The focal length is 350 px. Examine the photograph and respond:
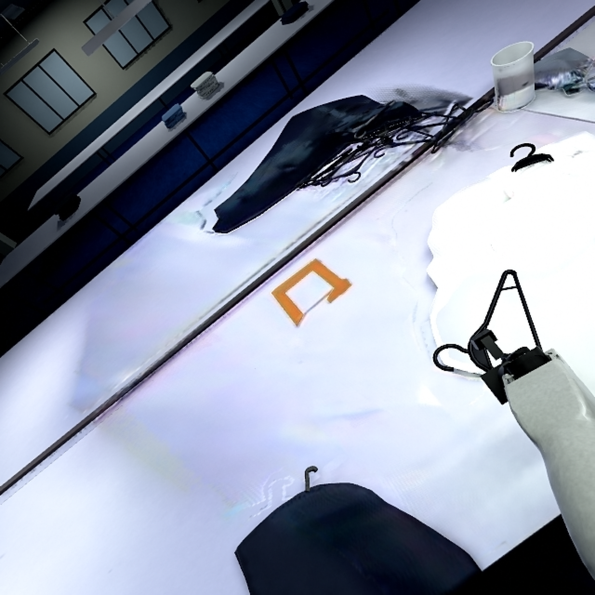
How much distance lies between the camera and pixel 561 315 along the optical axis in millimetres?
906

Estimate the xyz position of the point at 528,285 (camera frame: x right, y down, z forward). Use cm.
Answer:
(63.8, -3.2, 96.0)

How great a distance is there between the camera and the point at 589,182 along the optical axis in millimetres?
986

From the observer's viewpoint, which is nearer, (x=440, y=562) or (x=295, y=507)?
(x=440, y=562)

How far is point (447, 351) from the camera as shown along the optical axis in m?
1.046

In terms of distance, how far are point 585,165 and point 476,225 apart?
0.317 meters

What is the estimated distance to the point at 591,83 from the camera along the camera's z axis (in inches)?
53.78

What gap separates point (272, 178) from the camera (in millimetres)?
2219

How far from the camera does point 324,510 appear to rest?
951 millimetres

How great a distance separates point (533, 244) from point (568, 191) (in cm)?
20.8

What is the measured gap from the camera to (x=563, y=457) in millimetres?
400

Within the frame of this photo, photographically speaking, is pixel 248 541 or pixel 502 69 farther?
pixel 502 69

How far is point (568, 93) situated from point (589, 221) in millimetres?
863

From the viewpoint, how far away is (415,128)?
1.744m

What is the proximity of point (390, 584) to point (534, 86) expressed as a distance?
1.876 metres

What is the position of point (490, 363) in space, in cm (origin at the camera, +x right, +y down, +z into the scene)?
(44.7, 15.4, 80.6)

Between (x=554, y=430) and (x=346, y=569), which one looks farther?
(x=346, y=569)
